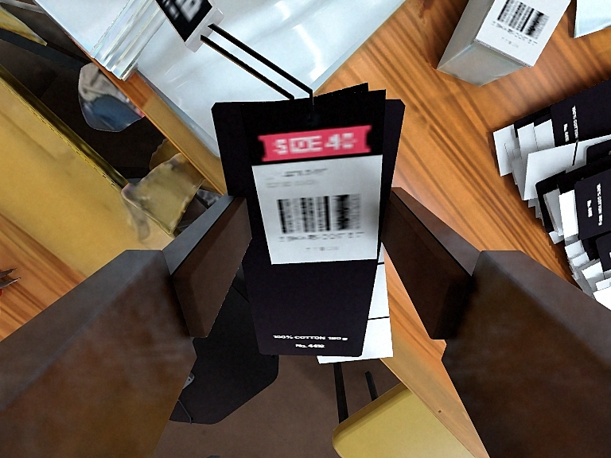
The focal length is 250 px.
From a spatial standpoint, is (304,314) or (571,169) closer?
(304,314)

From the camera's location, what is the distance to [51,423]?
0.022m

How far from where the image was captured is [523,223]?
214 millimetres

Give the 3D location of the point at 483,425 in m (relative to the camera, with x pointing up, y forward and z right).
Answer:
(-0.029, 0.037, 0.027)

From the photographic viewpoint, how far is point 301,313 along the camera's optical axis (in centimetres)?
10.3

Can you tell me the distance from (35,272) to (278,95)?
0.288 m

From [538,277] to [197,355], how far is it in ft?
3.029

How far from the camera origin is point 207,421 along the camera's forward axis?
0.836 metres

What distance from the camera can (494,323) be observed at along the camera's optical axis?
1.37 inches

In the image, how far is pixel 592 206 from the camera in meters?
0.174

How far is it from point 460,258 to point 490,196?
21.3cm

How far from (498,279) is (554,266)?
10.78 inches

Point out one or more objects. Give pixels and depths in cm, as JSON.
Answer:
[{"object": "black tag", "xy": [287, 164], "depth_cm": 6.9}, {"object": "small box", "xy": [462, 51], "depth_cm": 15.7}]

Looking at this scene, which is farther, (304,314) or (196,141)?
(196,141)

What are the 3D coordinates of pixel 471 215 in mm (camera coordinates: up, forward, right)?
(12, 214, 144)

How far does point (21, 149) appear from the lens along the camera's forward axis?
0.216m

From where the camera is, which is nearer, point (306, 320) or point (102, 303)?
point (102, 303)

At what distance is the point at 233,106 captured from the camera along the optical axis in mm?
63
